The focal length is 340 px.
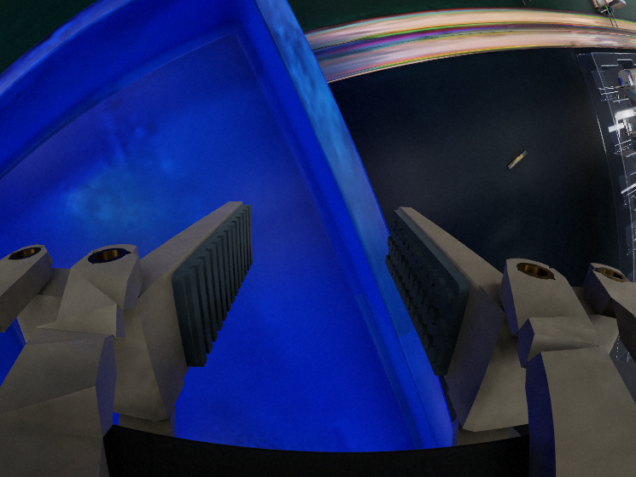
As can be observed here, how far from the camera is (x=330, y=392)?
0.235 m

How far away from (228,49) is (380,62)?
10.3cm

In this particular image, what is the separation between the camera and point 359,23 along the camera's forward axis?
209mm

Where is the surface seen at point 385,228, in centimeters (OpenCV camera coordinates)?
(3.0, -0.5, 14.9)

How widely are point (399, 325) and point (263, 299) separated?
98 millimetres

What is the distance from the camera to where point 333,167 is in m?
0.143

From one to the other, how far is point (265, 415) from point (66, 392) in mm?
248

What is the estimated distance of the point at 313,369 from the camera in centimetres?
23.1

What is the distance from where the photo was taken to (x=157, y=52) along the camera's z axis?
0.589 feet

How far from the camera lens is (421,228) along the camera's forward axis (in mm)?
80

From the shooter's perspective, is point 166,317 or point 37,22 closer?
point 166,317

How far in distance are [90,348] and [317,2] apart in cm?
26.4

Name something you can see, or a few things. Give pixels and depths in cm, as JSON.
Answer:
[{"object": "belt rail", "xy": [452, 33], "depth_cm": 22.1}, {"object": "white electrical component", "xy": [627, 81], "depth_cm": 23.5}]

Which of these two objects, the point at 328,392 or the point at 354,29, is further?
the point at 328,392

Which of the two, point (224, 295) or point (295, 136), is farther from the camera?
point (295, 136)

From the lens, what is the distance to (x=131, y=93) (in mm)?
189

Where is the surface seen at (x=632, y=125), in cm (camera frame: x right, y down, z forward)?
(34.6, -13.5, 24.7)

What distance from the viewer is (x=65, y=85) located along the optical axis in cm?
14.9
